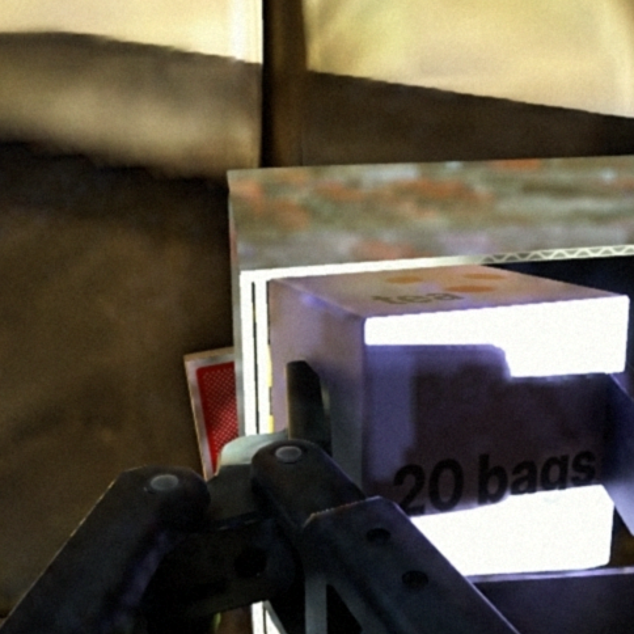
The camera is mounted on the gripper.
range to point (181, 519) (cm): 10.9
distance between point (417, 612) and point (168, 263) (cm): 42.9
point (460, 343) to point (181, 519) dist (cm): 5.8
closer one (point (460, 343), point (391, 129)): point (460, 343)
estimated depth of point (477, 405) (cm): 14.3
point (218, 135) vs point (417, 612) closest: point (417, 612)
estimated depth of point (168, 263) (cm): 49.4
